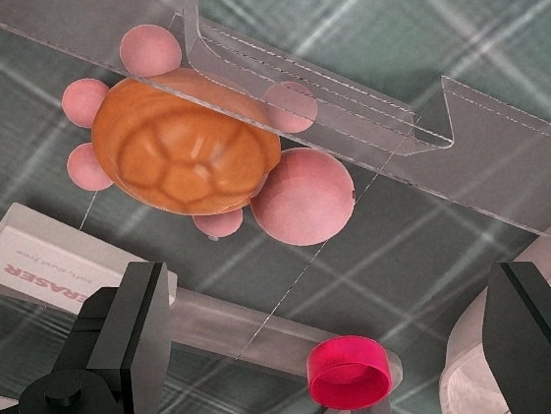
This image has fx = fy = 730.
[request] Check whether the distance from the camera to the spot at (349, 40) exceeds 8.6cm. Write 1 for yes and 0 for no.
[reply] 1
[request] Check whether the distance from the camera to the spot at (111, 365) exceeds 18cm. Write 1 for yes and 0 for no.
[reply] 0
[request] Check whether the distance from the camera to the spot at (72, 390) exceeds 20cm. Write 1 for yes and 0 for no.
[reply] 0
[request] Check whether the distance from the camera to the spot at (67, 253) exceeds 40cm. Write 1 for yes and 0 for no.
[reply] 0
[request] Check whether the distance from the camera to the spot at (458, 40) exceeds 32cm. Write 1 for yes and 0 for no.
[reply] 0
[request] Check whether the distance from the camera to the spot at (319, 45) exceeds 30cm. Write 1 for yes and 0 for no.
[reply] 0
